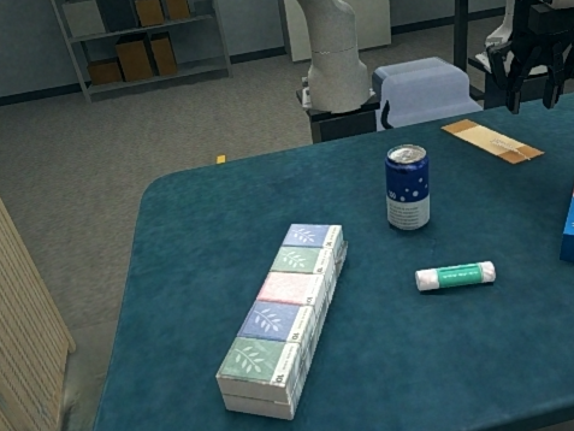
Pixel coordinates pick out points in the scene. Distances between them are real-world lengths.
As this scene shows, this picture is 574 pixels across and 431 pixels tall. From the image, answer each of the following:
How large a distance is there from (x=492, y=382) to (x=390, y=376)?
0.340ft

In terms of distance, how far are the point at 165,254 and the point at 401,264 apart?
1.205 feet

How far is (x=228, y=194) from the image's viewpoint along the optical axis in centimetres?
93.2

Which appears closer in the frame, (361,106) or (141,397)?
(141,397)

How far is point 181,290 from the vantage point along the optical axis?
713 millimetres

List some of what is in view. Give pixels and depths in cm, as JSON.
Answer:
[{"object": "blue white drink can", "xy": [414, 200], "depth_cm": 71.0}]

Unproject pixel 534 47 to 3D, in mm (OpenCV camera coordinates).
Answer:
(319, -216, 615)

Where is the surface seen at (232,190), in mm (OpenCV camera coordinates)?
(-102, -47, 941)

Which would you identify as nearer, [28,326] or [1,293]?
[1,293]

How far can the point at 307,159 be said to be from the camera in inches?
39.60

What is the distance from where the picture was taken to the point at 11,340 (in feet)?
4.228

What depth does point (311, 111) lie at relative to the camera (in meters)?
1.185

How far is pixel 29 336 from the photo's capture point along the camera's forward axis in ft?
4.601

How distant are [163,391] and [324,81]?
803 millimetres

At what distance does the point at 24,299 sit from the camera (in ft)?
4.710

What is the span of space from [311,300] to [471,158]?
1.646 ft

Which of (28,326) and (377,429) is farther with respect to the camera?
(28,326)

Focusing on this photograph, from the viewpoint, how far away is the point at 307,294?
0.586 metres
